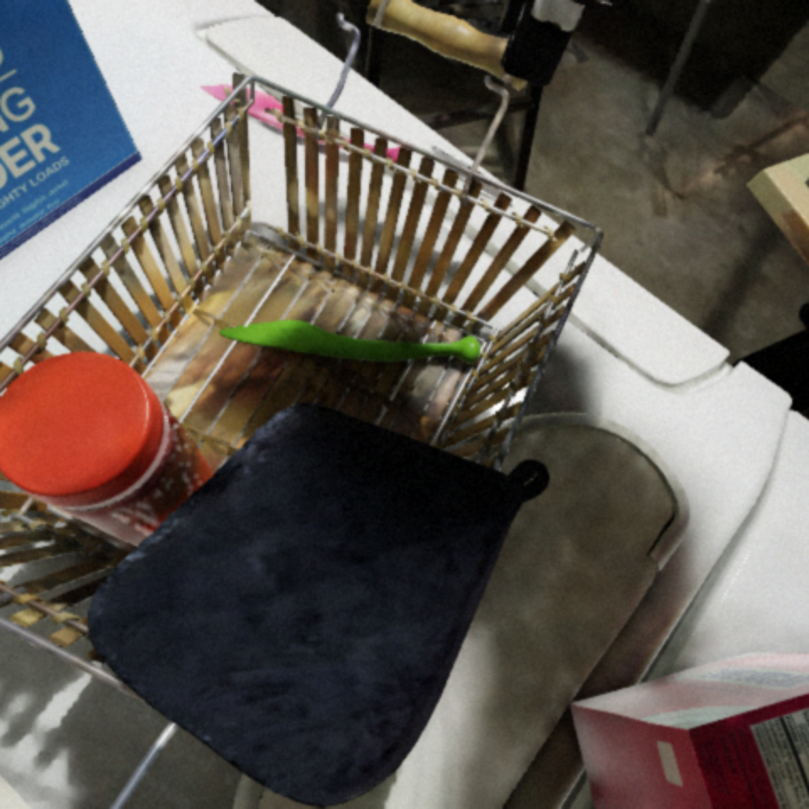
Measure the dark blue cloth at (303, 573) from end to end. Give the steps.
Real span ≈ 15.1 cm
Edge pixels: (214, 751), (379, 424)
Span in pixels = √((379 − 214)² + (751 − 424)²) = 366 px
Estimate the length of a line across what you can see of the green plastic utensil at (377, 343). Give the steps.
Real span ≈ 17.5 cm
Edge pixels: (219, 330), (480, 353)
Span in pixels = √((480 − 219)² + (353 − 330)²) = 262 px
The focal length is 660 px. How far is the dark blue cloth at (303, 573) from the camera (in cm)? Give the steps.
Distance = focal length × real span / span in pixels = 660 × 15.1 / 366 = 27.2 cm
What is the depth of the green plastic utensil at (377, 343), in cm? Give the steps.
Distance = focal length × real span / span in pixels = 660 × 17.5 / 262 = 44.1 cm
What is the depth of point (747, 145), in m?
1.891
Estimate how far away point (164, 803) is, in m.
0.337
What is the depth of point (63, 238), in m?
0.457
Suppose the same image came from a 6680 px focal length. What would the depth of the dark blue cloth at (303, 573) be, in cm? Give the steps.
Distance = focal length × real span / span in pixels = 6680 × 15.1 / 366 = 275.6 cm
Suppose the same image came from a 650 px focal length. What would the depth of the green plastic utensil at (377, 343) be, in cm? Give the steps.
Distance = focal length × real span / span in pixels = 650 × 17.5 / 262 = 43.4 cm
